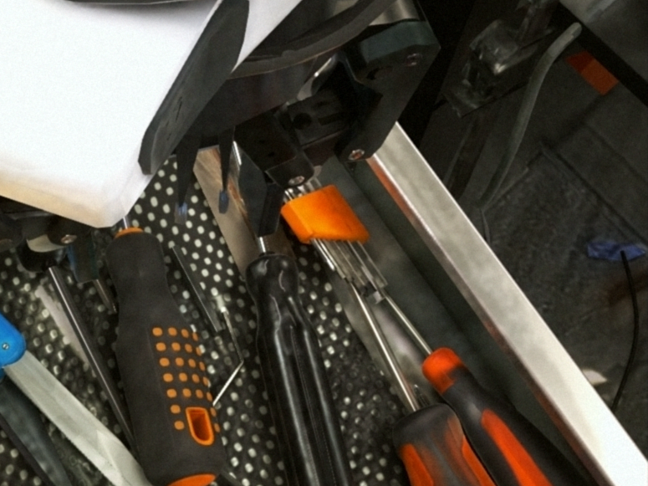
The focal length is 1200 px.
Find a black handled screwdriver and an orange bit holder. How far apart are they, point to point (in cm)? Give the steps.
Black handled screwdriver: at (293, 391), depth ≈ 44.6 cm
Orange bit holder: at (311, 216), depth ≈ 47.4 cm
Gap in the image plane ≈ 6.6 cm
Depth gap = 47.4 − 44.6 = 2.8 cm
Distance = √(gap in the image plane² + depth gap²) = √(6.6² + 2.8²) = 7.2 cm
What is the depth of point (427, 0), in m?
0.82
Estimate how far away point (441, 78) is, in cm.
86.1
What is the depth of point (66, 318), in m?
0.48
